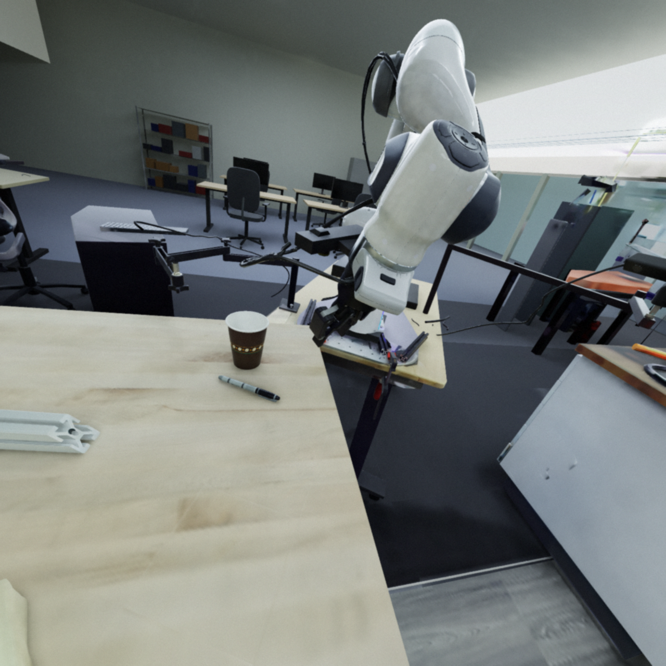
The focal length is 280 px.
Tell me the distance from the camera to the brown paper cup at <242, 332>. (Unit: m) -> I'd say 0.552 meters.
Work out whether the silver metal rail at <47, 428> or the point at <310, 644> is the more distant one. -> Probably the silver metal rail at <47, 428>.
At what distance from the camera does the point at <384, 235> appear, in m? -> About 0.328 meters.
